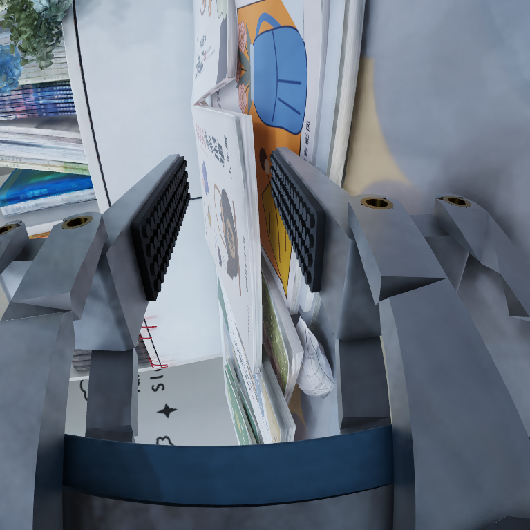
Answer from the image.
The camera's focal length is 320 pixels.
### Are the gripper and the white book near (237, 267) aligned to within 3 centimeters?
No.

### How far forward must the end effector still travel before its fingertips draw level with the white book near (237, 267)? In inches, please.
Approx. 2.0 inches.

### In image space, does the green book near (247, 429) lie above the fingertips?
No.

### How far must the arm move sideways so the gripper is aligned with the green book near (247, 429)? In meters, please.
0.027 meters right.

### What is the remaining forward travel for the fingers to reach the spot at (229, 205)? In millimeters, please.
Approx. 58 millimeters.

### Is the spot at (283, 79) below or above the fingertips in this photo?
Above.

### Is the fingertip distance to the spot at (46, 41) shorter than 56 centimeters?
Yes.

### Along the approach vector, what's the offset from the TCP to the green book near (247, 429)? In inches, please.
Approx. 4.4 inches.

